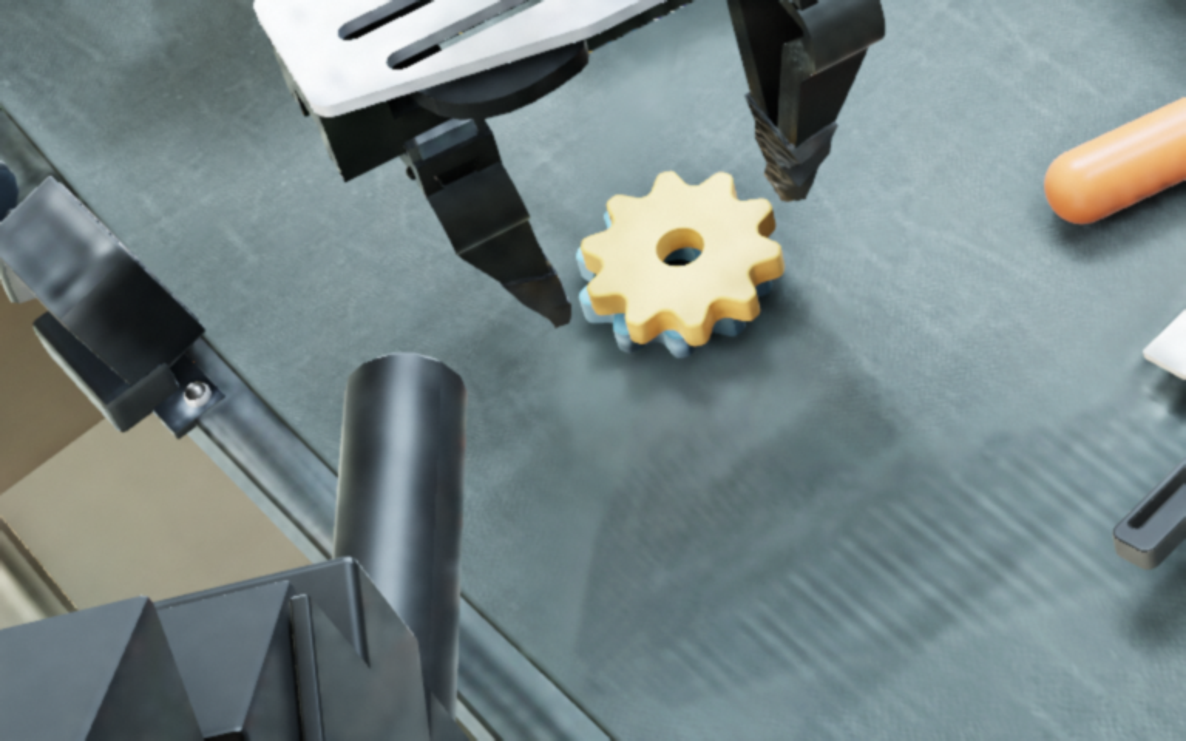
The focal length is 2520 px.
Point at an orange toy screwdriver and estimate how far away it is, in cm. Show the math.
Location: (1092, 178)
Edge pixels: (1108, 132), (1140, 200)
Size in the image = sqrt((1140 - 1108)^2 + (200 - 132)^2) = 75 px
Actual size: about 2.0 cm
Depth = focal length * actual size / size in the image = 2520 * 2.0 / 75 = 67.2 cm
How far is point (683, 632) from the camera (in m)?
0.62
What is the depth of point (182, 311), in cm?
67.8
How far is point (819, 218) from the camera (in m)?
0.68
